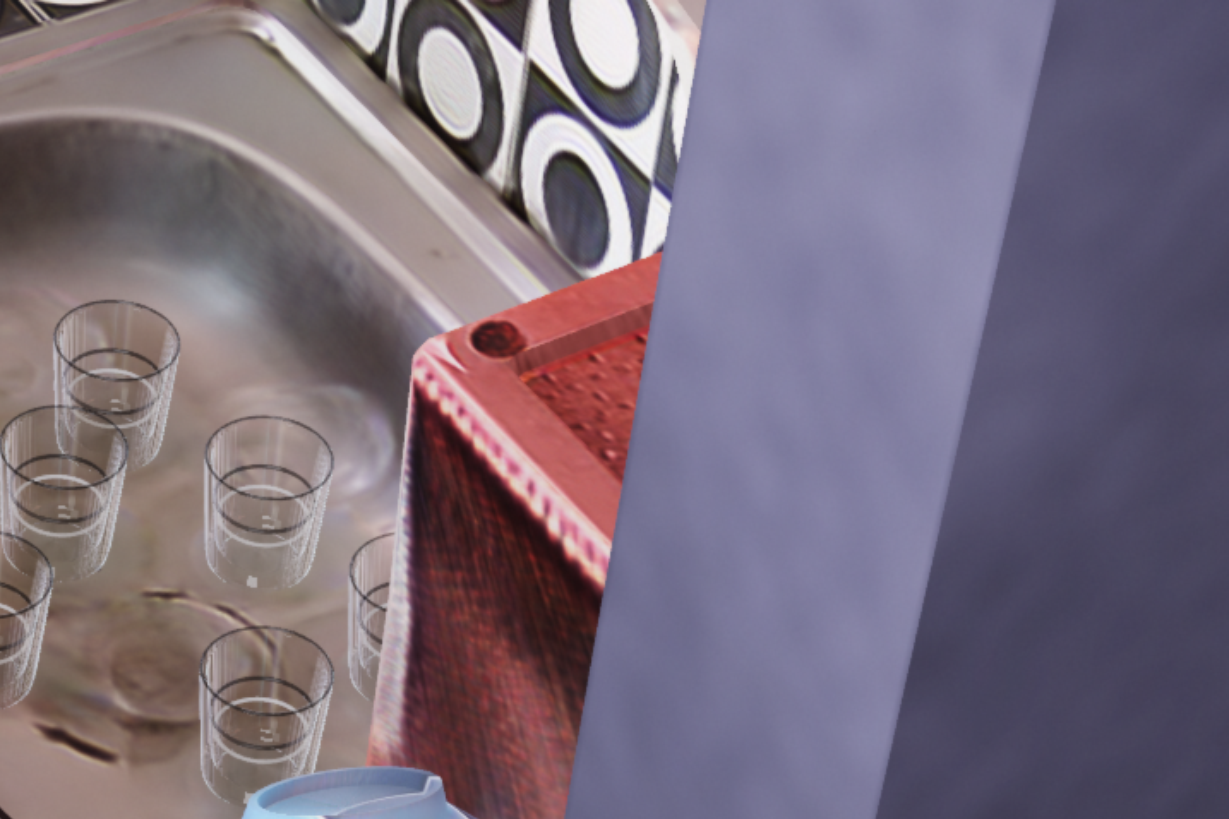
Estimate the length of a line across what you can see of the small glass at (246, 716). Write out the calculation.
Physical span ≈ 5.3 cm
Edges: (200, 717), (325, 715)
Span in the image = √((325 − 200)² + (717 − 715)²) = 125 px
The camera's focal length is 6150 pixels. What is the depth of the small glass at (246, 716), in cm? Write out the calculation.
Distance from the camera = focal length × physical span / span in the image = 6150 × 5.3 / 125 = 260.8 cm
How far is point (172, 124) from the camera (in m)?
2.875
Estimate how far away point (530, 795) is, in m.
2.382
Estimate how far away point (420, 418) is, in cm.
235.2
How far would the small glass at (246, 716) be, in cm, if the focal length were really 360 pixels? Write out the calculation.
Distance from the camera = focal length × physical span / span in the image = 360 × 5.3 / 125 = 15.3 cm
